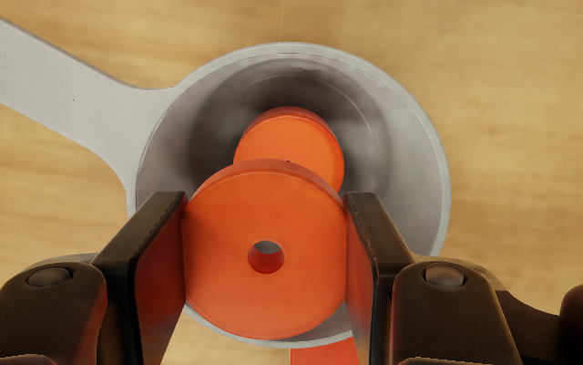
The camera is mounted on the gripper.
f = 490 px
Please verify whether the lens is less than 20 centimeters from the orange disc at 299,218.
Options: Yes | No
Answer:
Yes
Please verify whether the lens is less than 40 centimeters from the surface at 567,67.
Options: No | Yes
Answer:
Yes
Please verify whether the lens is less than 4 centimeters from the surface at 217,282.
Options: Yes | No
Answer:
No
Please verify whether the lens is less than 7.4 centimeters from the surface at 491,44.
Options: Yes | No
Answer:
No
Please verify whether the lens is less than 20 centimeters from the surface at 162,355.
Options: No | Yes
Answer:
Yes
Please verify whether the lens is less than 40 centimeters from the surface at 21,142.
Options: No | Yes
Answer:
Yes
